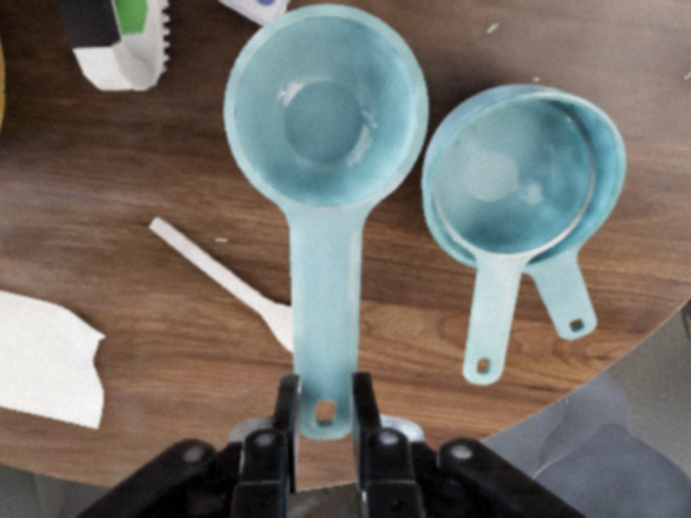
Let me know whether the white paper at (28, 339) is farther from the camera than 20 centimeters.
Yes.
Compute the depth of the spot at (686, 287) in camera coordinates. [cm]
34.9
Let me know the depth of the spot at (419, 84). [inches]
6.1
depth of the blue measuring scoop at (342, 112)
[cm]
18.4
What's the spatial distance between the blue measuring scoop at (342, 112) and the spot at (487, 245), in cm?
12.9
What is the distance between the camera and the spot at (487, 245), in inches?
10.9
